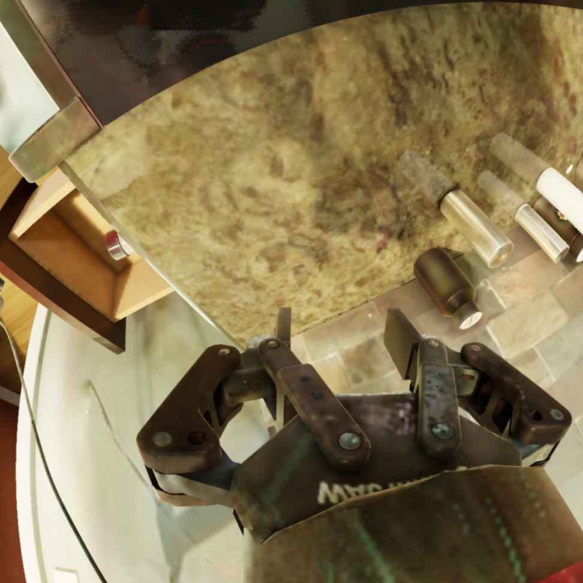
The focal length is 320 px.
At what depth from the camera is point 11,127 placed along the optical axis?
0.14 meters

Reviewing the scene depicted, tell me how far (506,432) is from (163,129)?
0.23 m

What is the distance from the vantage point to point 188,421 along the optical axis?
0.08 metres

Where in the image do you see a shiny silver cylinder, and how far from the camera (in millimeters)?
[453, 209], 260 millimeters

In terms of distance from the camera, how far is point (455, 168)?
249mm

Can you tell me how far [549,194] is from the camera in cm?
27.8

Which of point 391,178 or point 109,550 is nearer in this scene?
point 391,178

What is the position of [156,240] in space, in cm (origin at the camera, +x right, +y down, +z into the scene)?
(-10.2, -3.8, 22.4)

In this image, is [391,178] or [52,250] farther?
[52,250]

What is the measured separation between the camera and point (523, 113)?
8.34 inches

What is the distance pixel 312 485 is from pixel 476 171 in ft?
1.00

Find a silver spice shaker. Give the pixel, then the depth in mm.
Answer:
(553, 246), 278 mm

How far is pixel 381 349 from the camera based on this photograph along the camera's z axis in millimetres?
334

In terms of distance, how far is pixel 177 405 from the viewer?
86 mm

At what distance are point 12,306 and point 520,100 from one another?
6.491 feet

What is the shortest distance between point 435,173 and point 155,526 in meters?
0.51

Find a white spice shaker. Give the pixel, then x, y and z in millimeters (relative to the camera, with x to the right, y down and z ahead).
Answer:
(567, 200), at (310, -105, 253)

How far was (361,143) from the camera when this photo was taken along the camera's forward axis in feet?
0.69

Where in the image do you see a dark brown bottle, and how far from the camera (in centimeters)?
(442, 286), 30.2 centimeters

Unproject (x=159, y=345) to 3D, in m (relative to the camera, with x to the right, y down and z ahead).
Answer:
(-0.206, 0.083, 0.462)

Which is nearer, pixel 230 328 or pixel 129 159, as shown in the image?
pixel 129 159
